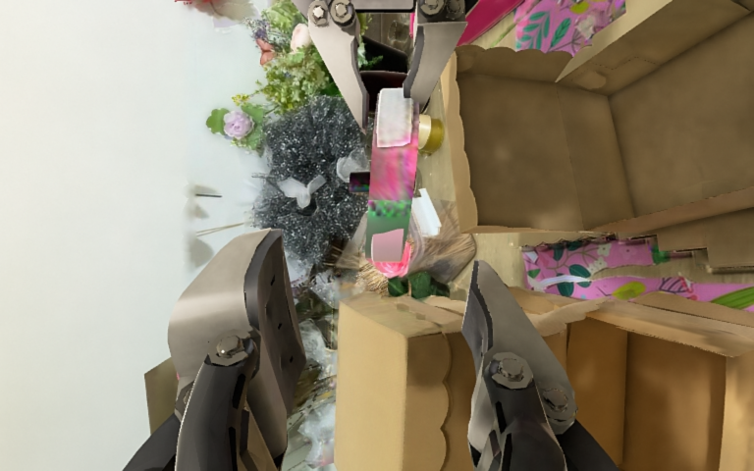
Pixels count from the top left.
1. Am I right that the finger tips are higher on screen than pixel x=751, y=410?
yes
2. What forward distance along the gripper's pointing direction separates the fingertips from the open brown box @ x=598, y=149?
~23.5cm
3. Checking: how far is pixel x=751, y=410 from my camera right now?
~19.4cm
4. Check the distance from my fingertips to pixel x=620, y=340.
~26.8cm
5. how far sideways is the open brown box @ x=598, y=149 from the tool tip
19.5cm to the right
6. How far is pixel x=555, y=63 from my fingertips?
~29.5cm
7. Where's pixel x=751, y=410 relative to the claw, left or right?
right
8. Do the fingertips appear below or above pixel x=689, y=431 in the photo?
above
